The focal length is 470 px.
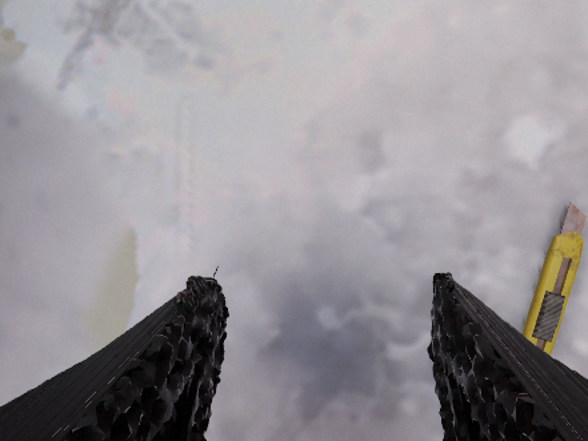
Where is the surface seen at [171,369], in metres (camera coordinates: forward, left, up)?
(0.080, 0.020, -0.025)

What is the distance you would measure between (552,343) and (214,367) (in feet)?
0.539

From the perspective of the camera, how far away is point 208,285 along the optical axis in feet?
0.320

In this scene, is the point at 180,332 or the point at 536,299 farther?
the point at 536,299

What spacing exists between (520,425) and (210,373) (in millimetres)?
61

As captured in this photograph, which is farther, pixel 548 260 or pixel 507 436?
pixel 548 260

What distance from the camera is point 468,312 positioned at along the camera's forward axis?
3.08 inches

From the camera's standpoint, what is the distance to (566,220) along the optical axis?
0.646ft

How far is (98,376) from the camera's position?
0.063m

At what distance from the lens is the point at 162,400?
2.86 inches

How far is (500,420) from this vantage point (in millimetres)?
60

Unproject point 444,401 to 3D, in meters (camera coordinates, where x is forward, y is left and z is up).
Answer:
(0.091, -0.030, -0.037)

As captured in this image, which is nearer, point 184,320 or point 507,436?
point 507,436

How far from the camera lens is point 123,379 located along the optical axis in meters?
0.063

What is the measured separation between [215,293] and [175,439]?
0.028 meters

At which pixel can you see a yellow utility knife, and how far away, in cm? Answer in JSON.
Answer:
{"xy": [551, 289], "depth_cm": 19.6}

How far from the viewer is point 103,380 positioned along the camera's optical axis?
0.062 meters
